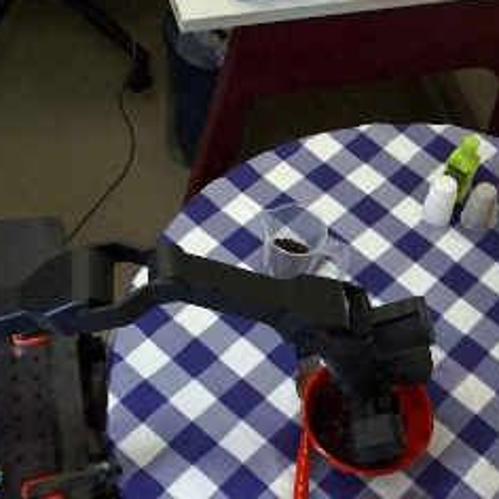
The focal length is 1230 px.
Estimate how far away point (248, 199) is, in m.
1.736
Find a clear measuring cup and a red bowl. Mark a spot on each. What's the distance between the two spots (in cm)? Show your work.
Clear measuring cup: pixel (316, 239), depth ≈ 165.2 cm
Red bowl: pixel (417, 404), depth ≈ 151.9 cm
Gap across the image ≈ 23.1 cm
Depth gap = 165.2 - 151.9 = 13.3 cm
Straight-line distance = sqrt(gap across the image^2 + depth gap^2) = sqrt(23.1^2 + 13.3^2) = 26.7 cm
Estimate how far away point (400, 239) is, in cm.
173.0
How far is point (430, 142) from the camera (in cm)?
185.6
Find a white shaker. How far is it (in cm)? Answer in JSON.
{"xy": [438, 197], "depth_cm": 171.9}
